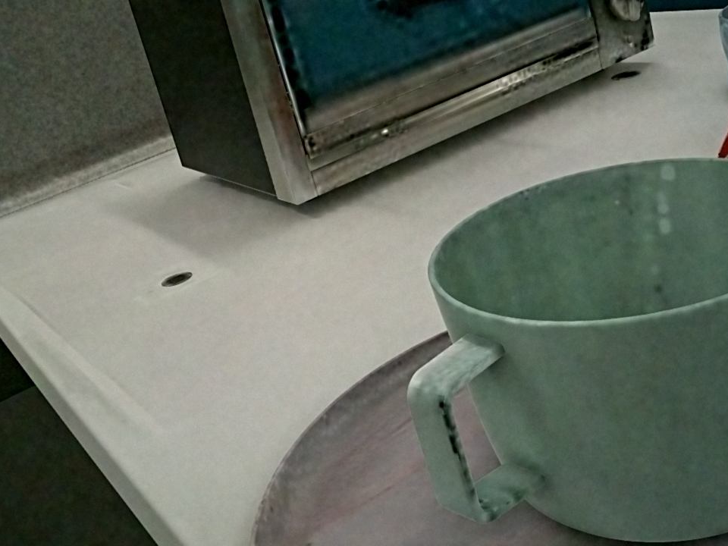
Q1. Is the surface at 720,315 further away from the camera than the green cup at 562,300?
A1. No.

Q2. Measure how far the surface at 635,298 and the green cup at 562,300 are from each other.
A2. About 1.1in.

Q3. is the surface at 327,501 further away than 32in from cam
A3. No.

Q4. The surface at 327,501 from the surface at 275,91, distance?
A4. About 14.7in.

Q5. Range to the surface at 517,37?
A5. About 29.9in.

